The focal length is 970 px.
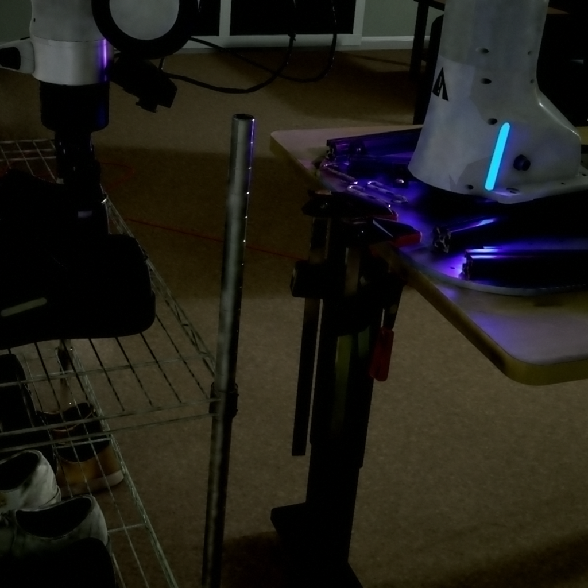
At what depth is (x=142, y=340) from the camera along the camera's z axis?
2.310m

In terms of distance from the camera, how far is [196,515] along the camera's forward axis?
68.92 inches

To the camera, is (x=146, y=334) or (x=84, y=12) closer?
(x=84, y=12)

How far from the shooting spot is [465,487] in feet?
6.190

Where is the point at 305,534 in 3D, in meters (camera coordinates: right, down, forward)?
(0.019, 0.389, 1.575)

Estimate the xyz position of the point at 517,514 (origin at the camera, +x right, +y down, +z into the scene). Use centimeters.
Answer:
(41.8, 41.4, 182.4)

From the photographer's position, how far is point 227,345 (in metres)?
1.008

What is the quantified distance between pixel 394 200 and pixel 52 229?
17.46 inches

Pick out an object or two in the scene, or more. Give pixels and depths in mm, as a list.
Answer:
- wire rack (240, 134): 909 mm

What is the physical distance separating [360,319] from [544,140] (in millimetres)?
297

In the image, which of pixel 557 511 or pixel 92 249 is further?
pixel 557 511

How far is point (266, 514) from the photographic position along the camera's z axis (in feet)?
5.798

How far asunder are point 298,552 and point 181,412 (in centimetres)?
53.3

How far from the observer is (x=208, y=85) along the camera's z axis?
3.369 ft

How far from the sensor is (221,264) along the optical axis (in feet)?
8.981

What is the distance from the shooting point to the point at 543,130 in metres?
1.097

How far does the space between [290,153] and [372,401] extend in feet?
3.083

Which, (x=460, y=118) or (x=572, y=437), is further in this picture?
(x=572, y=437)
